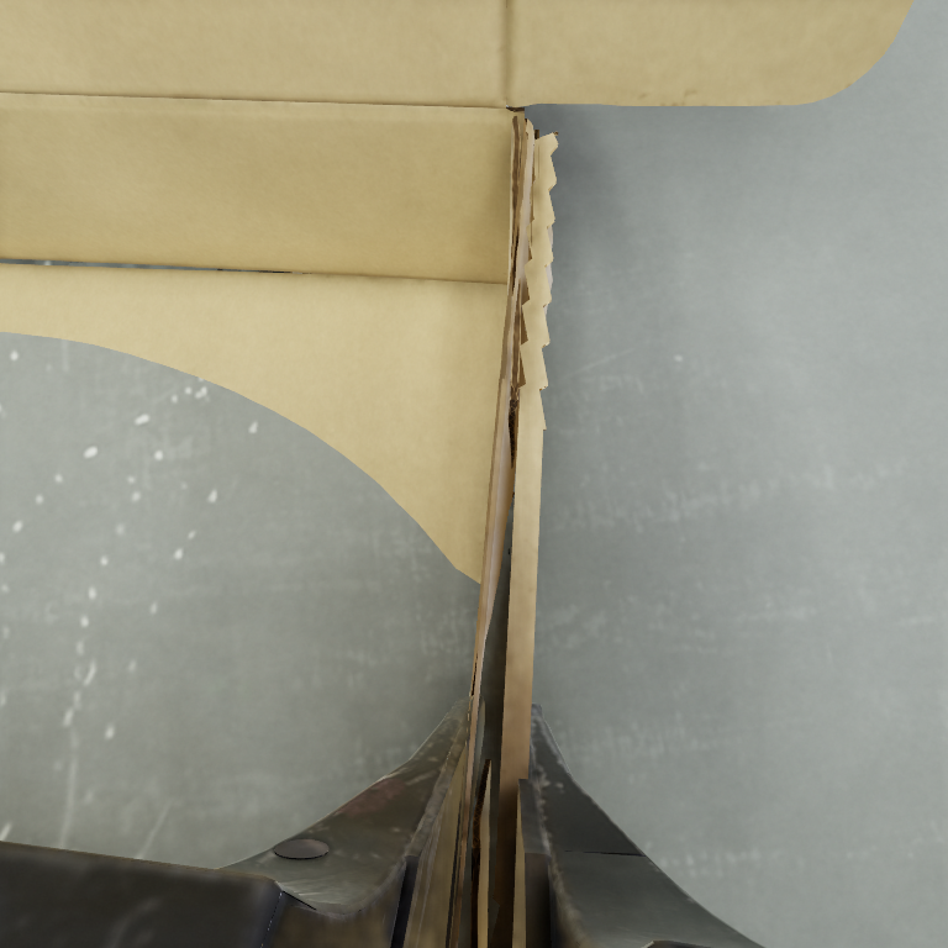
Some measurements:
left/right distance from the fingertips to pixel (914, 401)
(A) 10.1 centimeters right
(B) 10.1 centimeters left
(A) 10.1 centimeters right
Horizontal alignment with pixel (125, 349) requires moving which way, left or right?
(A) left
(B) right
(A) left
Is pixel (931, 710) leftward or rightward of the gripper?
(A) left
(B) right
(B) right
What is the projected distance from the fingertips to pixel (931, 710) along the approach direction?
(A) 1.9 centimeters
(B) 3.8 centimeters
(A) 1.9 centimeters
